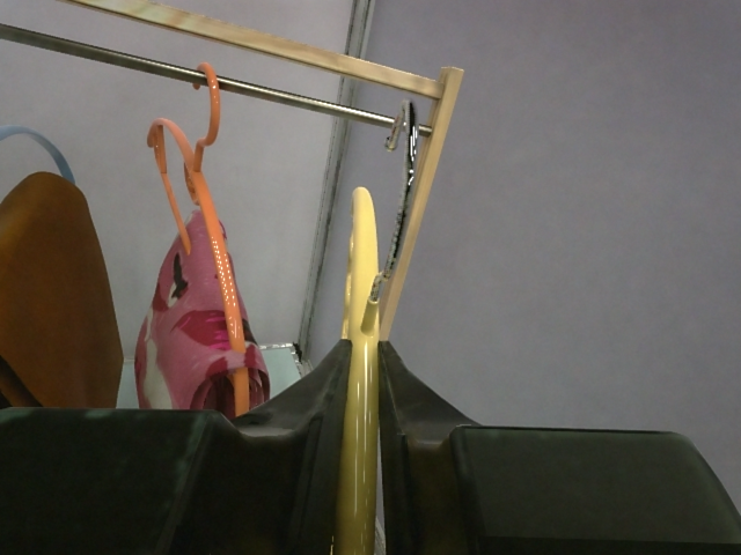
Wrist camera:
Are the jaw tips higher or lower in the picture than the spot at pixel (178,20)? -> lower
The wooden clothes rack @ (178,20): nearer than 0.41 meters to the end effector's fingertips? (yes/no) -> yes
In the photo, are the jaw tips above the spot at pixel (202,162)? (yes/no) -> no
